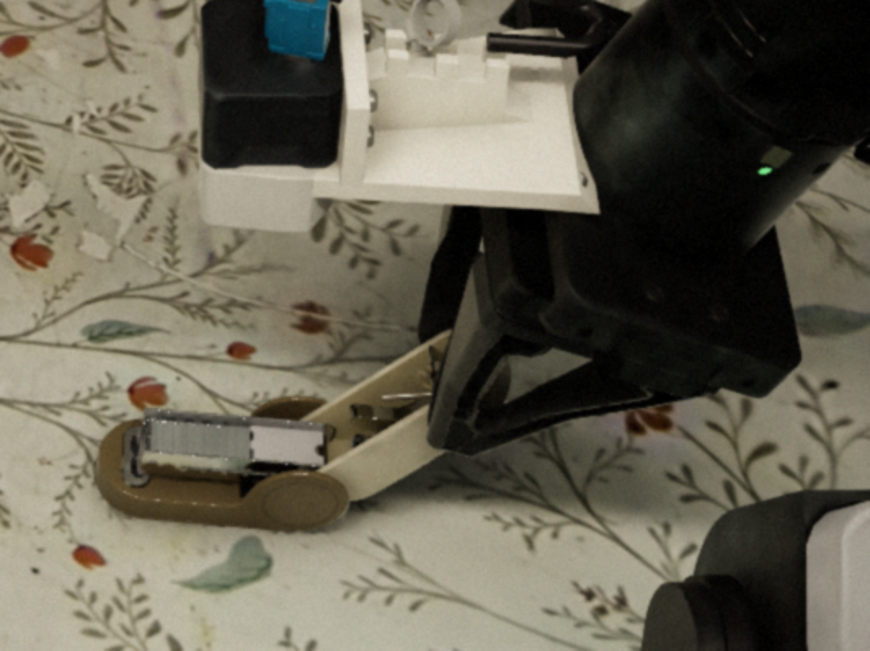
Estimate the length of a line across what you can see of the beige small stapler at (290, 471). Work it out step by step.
True span ~ 3.6 cm
Endpoints: (272, 400), (305, 529)
Apparent span = sqrt((305 - 272)**2 + (529 - 400)**2) = 133 px
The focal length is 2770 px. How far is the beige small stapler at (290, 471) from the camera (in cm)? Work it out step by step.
Depth = focal length * true span / apparent span = 2770 * 3.6 / 133 = 75.0 cm
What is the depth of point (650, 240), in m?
0.632
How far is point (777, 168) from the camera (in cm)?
61.3
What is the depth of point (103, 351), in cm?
77.1
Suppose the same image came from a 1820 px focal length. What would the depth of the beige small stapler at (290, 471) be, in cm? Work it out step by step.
Depth = focal length * true span / apparent span = 1820 * 3.6 / 133 = 49.3 cm
